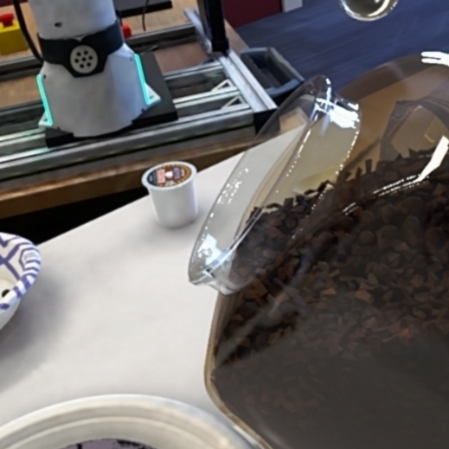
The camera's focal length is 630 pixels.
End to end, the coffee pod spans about 60 mm.
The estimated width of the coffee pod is 41 mm.
